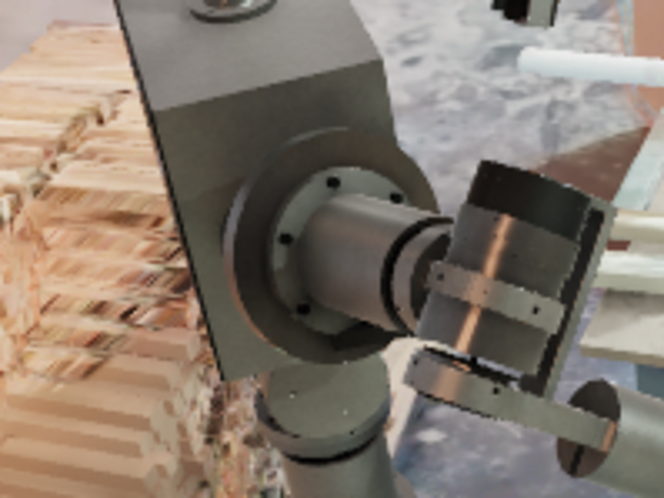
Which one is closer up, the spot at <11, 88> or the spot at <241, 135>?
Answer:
Looks like the spot at <241, 135>.
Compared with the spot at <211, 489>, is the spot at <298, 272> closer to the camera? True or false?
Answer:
true
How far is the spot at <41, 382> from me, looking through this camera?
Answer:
Roughly 2.22 metres from the viewpoint.
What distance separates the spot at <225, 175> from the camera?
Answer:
The depth is 1.20 metres.
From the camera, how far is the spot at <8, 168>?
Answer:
Its depth is about 2.29 metres.
